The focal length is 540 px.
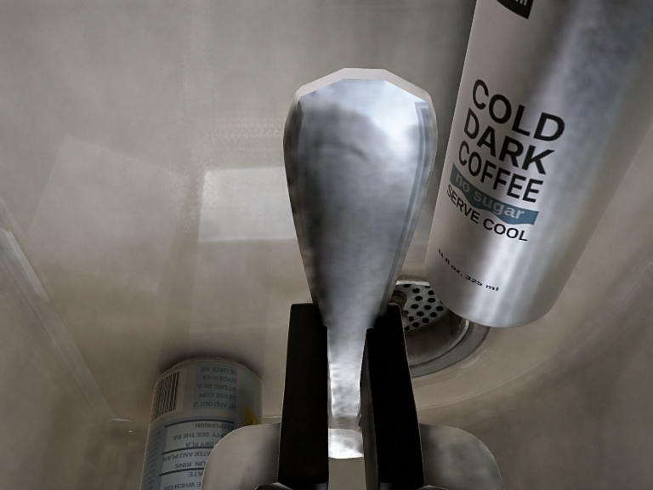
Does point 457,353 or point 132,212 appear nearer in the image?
point 132,212

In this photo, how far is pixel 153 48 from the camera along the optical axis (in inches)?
7.07

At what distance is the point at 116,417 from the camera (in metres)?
0.373

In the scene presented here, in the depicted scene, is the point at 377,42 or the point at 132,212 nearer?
the point at 377,42

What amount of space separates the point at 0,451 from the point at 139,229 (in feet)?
0.407

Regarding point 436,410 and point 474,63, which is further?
point 436,410

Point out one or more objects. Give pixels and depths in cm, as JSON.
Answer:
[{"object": "metal spoon", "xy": [349, 230], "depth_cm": 7.6}]

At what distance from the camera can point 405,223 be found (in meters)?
0.074

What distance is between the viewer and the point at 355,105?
0.057 m

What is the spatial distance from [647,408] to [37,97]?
0.309 metres

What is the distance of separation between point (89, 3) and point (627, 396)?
306 mm

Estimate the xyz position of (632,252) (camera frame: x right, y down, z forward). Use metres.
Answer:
(0.150, 0.004, 0.266)

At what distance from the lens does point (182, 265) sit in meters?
0.264

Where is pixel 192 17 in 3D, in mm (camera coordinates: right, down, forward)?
(-42, -72, 172)

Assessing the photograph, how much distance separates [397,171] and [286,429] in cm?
4.5

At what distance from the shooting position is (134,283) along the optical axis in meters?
0.272

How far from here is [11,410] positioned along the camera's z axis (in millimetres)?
263

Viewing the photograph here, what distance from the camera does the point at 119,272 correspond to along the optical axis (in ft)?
0.868
